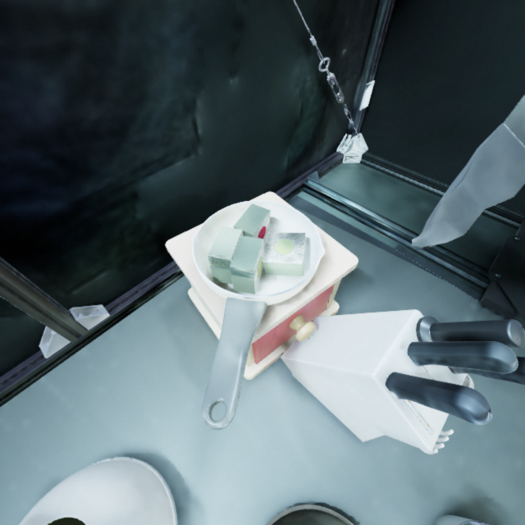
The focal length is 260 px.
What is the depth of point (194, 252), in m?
0.240
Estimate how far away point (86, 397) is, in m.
0.294
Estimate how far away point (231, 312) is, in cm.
20.3
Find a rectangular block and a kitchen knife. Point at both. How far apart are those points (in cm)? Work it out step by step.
Rectangular block: at (221, 268), depth: about 22.7 cm
Kitchen knife: at (486, 354), depth: about 14.5 cm
Offset in the image plane: about 16.5 cm
Depth offset = 22.7 - 14.5 = 8.2 cm
Distance = sqrt(offset in the image plane^2 + depth offset^2) = sqrt(16.5^2 + 8.2^2) = 18.4 cm
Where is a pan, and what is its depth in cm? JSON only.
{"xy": [220, 380], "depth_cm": 16.6}
